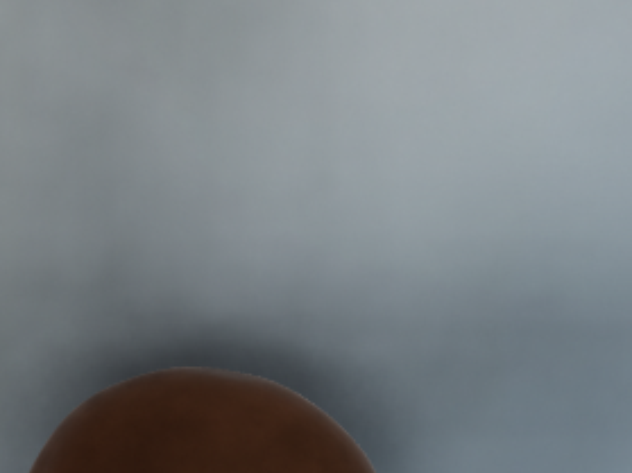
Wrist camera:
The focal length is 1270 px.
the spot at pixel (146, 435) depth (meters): 0.122
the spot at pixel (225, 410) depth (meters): 0.125
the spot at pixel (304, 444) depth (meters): 0.125
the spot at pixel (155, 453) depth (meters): 0.121
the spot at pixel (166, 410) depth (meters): 0.124
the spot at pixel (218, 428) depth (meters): 0.123
